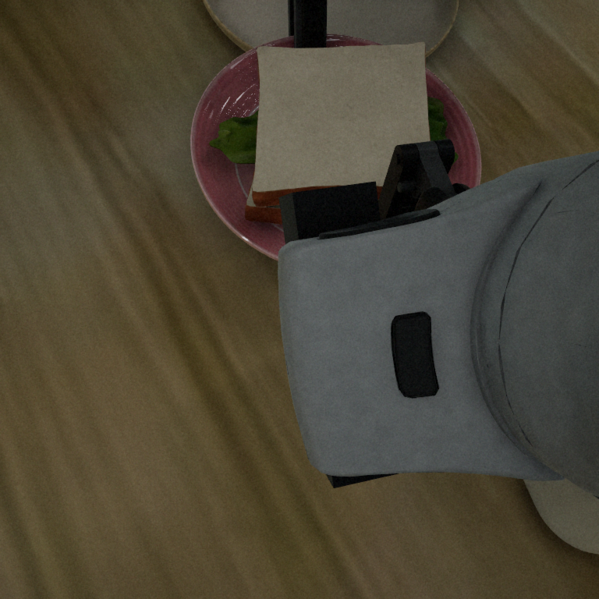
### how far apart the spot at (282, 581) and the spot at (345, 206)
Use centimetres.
24.2 cm

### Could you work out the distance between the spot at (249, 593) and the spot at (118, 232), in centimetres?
24.2 cm

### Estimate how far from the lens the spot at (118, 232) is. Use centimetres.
40.0 cm

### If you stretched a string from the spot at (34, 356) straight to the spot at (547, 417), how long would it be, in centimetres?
32.0 cm

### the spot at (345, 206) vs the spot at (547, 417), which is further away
The spot at (345, 206)

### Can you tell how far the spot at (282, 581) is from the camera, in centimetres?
32.4 cm

